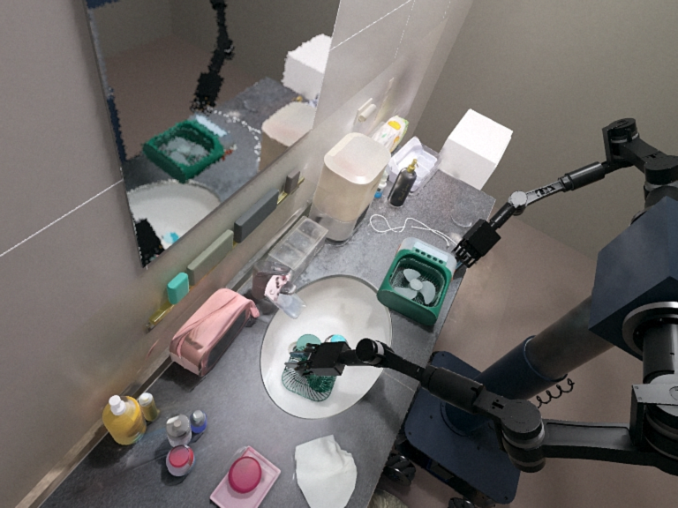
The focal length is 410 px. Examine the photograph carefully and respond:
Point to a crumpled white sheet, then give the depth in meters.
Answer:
(314, 461), 0.990 meters

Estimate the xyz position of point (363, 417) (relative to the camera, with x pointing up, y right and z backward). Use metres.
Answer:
(-0.437, 0.065, -1.089)

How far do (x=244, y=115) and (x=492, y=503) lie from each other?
171.2 cm

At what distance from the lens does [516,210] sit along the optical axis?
142.2cm

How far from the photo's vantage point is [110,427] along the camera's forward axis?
2.704ft

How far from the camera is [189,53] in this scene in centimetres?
55.4

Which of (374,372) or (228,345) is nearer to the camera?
(228,345)

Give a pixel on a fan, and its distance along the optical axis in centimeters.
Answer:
(428, 292), 134.0 centimeters

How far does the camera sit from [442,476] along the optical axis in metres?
1.66

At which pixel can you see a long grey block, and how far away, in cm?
(207,259), 92.0 cm

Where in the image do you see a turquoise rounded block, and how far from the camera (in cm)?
[175, 293], 85.9 cm

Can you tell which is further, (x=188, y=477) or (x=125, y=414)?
(x=188, y=477)

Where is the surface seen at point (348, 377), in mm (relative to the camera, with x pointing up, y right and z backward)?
(-405, 30, -1334)

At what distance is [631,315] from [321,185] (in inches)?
33.98

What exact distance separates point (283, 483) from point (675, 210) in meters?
1.11

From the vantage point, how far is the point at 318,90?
3.334 ft

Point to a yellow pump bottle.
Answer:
(125,413)

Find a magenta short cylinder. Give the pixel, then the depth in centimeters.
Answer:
(245,474), 91.2 centimeters

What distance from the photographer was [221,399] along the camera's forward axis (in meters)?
1.03

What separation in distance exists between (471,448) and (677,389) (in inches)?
44.67

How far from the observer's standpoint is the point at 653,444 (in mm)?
700

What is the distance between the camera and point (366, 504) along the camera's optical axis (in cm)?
96.5

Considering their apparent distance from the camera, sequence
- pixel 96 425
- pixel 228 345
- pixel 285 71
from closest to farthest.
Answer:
pixel 285 71, pixel 96 425, pixel 228 345
